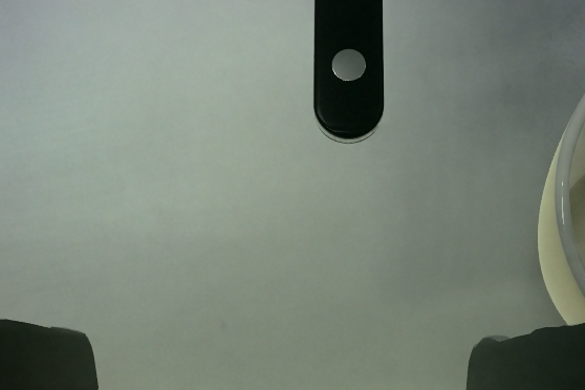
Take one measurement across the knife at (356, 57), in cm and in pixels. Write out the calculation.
True span ≈ 1.3 cm
Opposite edges: (313, 57), (383, 57)
Span in pixels = 383 − 313 = 70 px
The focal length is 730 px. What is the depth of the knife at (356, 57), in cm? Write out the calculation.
Distance from the camera = focal length × true span ÷ span in pixels = 730 × 1.3 ÷ 70 = 13.6 cm
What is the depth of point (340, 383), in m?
0.246
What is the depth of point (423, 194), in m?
0.255
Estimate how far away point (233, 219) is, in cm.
26.7
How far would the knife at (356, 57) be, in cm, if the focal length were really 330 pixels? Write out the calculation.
Distance from the camera = focal length × true span ÷ span in pixels = 330 × 1.3 ÷ 70 = 6.1 cm
